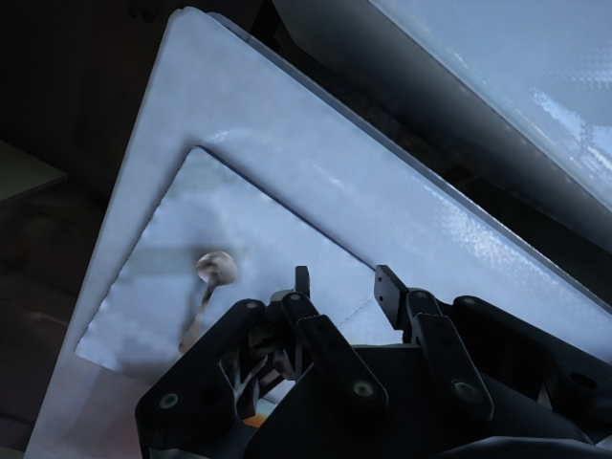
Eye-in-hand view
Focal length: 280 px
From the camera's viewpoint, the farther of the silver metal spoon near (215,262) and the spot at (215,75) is the silver metal spoon near (215,262).
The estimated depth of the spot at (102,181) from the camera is 1186mm.
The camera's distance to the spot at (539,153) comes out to 219mm.
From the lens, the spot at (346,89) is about 990mm away.
